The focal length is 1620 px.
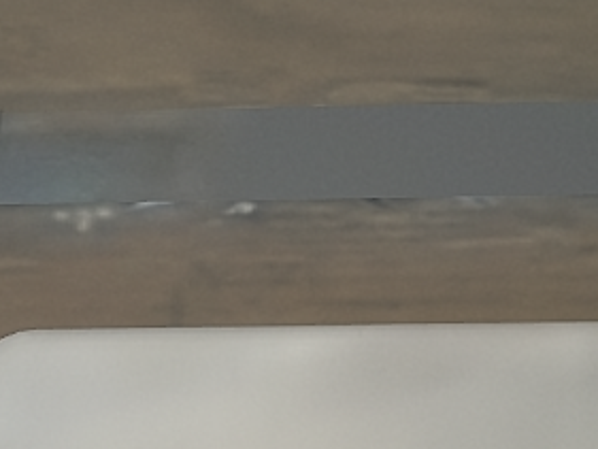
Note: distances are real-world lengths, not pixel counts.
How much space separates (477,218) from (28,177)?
0.076m

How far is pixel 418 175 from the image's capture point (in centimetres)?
27.6

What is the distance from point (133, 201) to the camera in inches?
10.80

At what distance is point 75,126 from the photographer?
0.280 metres

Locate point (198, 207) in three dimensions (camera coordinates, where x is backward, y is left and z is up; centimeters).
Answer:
(-27.4, 1.7, 0.3)

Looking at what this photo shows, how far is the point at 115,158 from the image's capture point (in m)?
0.278

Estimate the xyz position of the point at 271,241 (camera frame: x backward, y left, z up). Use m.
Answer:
(-0.271, 0.005, -0.003)

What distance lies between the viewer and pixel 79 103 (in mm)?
282

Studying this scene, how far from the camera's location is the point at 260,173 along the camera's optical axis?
27.6 cm

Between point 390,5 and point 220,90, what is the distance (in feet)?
0.112

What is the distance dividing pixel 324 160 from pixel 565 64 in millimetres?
45

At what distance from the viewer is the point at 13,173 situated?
27.7 cm

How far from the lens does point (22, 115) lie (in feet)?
0.922

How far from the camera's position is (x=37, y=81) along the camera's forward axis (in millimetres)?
284

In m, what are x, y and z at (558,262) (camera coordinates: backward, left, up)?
(-0.269, -0.043, -0.006)
